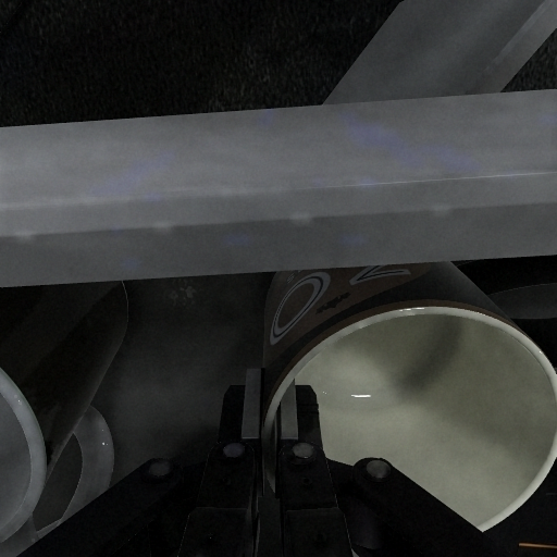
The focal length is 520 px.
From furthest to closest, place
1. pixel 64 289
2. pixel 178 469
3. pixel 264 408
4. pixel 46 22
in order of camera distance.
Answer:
pixel 46 22 > pixel 64 289 > pixel 264 408 > pixel 178 469

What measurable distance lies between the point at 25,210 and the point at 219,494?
0.248 ft

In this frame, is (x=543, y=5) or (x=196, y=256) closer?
(x=196, y=256)

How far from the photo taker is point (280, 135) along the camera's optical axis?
0.469ft

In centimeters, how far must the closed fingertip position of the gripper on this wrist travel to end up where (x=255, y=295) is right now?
6.7

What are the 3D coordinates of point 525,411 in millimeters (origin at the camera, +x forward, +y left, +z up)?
(173, -81, -44)

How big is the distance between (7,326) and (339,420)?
0.137 metres

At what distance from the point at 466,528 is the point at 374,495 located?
0.80 inches

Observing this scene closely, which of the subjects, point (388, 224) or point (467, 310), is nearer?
point (388, 224)

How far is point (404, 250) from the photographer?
97 millimetres

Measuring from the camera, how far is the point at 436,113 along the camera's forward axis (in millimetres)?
167

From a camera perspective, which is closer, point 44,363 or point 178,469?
point 178,469

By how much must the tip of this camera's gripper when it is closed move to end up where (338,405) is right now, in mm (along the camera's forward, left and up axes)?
(56, -30, -18)

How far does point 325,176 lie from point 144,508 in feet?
0.278

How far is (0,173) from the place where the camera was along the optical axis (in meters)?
0.115

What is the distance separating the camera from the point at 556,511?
0.905 feet

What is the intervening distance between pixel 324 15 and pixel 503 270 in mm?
739

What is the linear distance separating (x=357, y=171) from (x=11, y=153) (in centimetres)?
10.4

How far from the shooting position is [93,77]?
2.814 feet

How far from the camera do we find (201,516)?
111mm

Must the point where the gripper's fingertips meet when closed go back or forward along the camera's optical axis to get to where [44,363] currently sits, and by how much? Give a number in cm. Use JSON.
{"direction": "back", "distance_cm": 2.3}

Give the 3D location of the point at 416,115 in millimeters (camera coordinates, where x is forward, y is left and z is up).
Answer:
(165, -43, 51)

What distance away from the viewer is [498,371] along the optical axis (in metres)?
0.191

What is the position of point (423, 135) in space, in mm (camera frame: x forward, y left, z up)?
(125, -35, 34)

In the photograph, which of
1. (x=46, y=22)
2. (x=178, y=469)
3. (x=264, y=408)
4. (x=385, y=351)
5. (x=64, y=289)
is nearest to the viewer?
(x=178, y=469)

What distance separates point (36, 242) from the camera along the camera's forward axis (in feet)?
0.296

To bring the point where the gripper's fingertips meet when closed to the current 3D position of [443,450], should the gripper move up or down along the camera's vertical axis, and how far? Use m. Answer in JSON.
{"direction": "down", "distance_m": 0.027}
